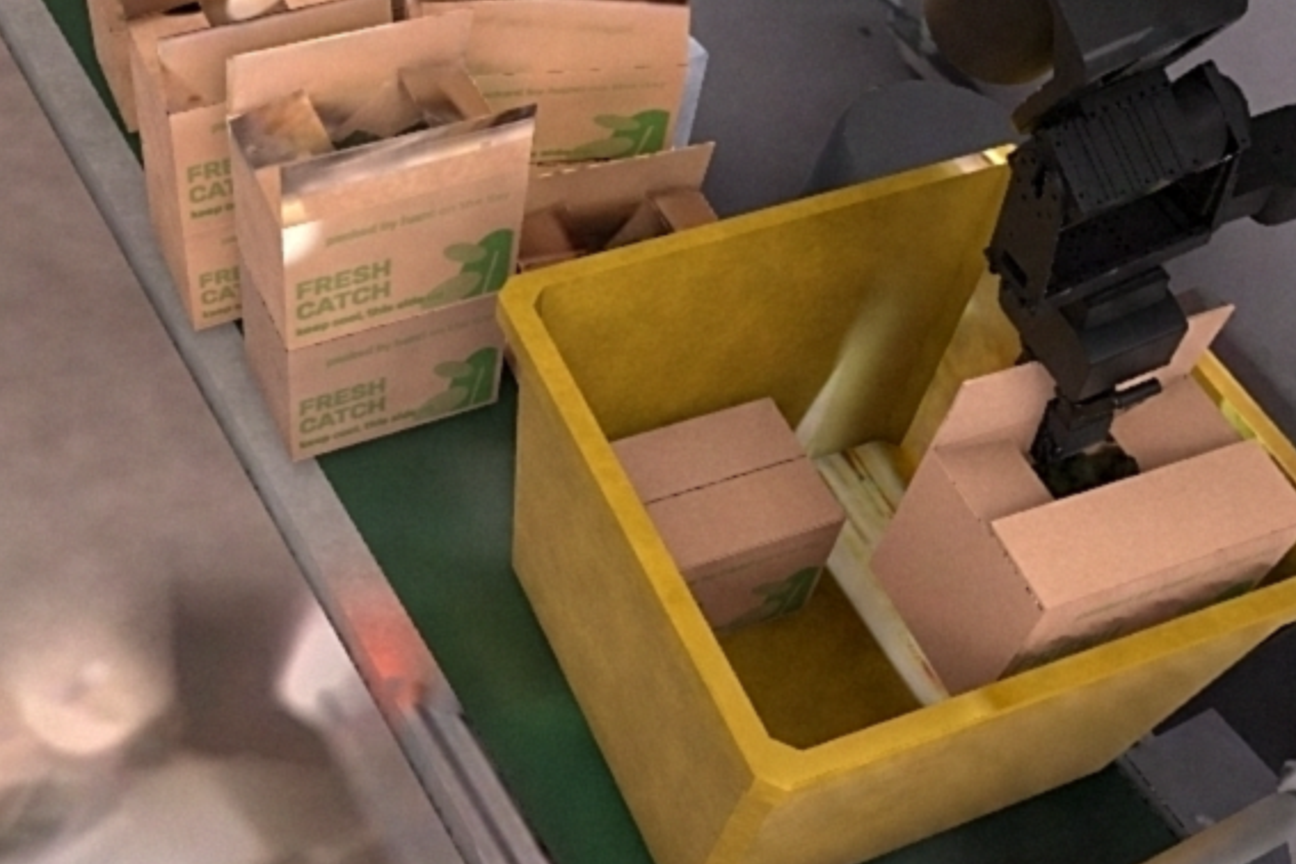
the carton near (428, 193) how wide
Answer in centimetres. Round it. -> The carton near (428, 193) measures 21 centimeters across.
what depth is the carton near (428, 193) at
Answer in centimetres. Round it. -> The range from the camera to the carton near (428, 193) is 101 centimeters.
